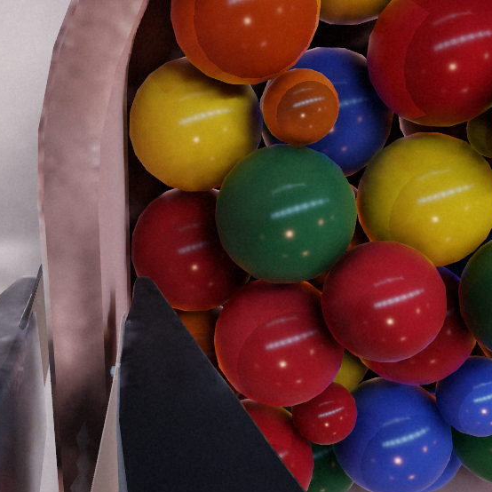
How far must the jaws travel forward to reach the level of the green bead located at (x=265, y=194)?
1.3 centimetres
What forward distance along the gripper's pointing direction separates the fingertips from the orange bead located at (x=293, y=103)?
1.8 centimetres
Current distance from fingertips to the yellow bead located at (x=408, y=184)?
A: 2.1 centimetres B: 4.2 centimetres C: 15.7 centimetres D: 8.1 centimetres
B: 4.2 centimetres
How far must the arm move sideways so the gripper is aligned with the orange bead located at (x=293, y=103)?
A: right 2.3 centimetres B: left 2.3 centimetres
A: right 2.3 centimetres
Tell me the distance from the camera to the bead located at (x=365, y=297).
A: 3.2 centimetres B: 6.3 centimetres C: 8.8 centimetres D: 4.5 centimetres
C: 8.8 centimetres
How far sideways must you move the gripper to be aligned with the bead located at (x=365, y=297)?
A: left 3.1 centimetres B: right 3.1 centimetres
B: right 3.1 centimetres
